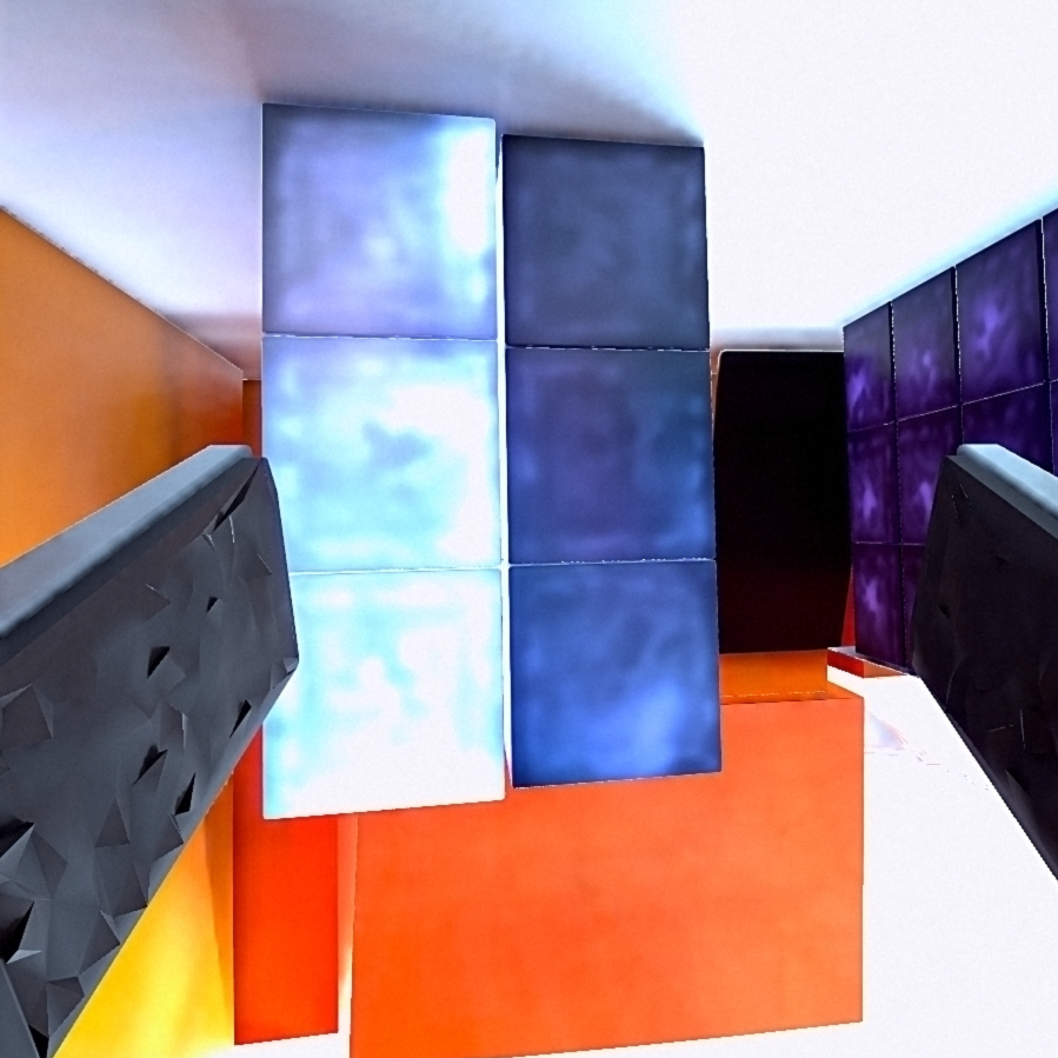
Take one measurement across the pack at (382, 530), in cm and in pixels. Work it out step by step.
Physical size ≈ 13.1 cm
Opposite edges: (382, 110), (383, 809)
Size in pixels = √((383 - 382)² + (809 - 110)²) = 699 px
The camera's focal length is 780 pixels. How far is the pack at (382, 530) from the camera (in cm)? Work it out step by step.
Distance from the camera = focal length × physical size / size in pixels = 780 × 13.1 / 699 = 14.6 cm
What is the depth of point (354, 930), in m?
0.38
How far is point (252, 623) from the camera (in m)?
0.07
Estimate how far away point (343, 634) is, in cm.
14.3
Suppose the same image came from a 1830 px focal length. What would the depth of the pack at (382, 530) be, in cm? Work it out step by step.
Distance from the camera = focal length × physical size / size in pixels = 1830 × 13.1 / 699 = 34.3 cm
